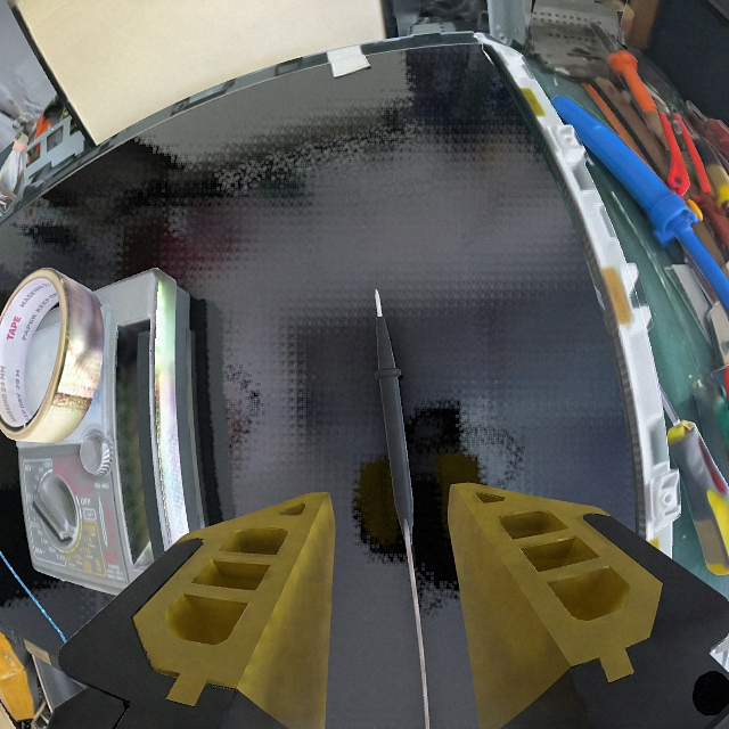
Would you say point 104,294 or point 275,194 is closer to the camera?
point 104,294

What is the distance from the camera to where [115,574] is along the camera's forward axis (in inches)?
5.17

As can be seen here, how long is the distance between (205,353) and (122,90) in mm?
427

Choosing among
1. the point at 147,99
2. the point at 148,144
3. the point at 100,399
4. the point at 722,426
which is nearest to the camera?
the point at 100,399

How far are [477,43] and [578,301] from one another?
8.22 inches

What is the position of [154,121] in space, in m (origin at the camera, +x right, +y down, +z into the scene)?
(-0.176, -0.203, 0.233)

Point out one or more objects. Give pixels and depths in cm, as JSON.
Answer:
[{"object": "red pliers", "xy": [682, 183], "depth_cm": 19.8}, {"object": "grey multimeter", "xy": [142, 490], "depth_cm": 15.4}, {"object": "blue desoldering pump", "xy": [652, 190], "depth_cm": 21.0}, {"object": "masking tape roll", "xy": [87, 337], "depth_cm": 14.0}, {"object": "black multimeter probe", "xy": [390, 403], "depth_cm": 15.1}]

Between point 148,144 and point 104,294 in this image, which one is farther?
point 148,144

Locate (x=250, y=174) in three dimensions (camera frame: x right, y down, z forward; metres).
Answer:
(-0.069, -0.113, 0.198)

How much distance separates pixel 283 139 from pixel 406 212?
0.10 metres

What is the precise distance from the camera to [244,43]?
0.990ft

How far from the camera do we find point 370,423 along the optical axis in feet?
0.52

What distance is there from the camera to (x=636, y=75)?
0.24 metres

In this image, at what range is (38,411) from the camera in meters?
0.12

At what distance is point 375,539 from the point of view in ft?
0.49

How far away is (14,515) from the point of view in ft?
0.61

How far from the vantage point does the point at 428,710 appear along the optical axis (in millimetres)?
127

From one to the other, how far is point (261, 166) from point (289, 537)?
0.21 m
